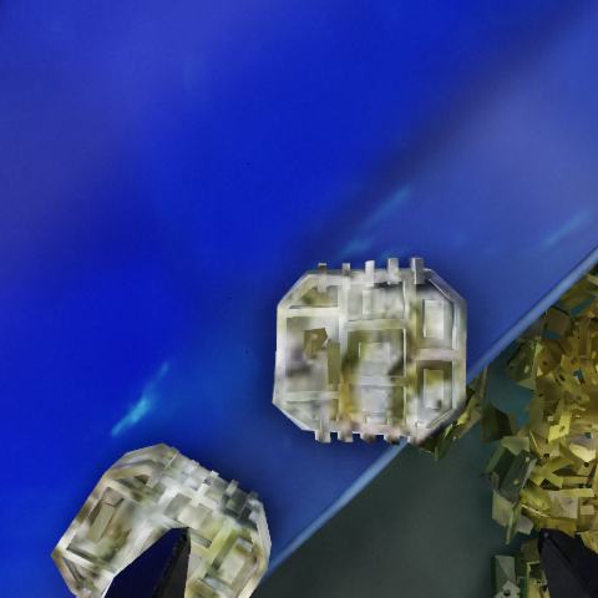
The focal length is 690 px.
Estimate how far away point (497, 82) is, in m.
0.179
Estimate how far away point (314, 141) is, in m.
0.179
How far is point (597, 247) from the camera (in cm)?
17.9
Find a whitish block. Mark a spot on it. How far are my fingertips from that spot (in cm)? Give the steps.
Where the fingertips would meet: pixel (364, 536), depth ≈ 13.3 cm
Whitish block: pixel (376, 335), depth ≈ 17.0 cm
Forward = object depth − fingertip depth = 17.0 − 13.3 = 3.7 cm
Right of the fingertips ≈ 0.6 cm
Down from the fingertips ≈ -3.7 cm
Distance = √(forward² + right² + down²) = √(3.7² + 0.6² + (-3.7)²) = 5.3 cm
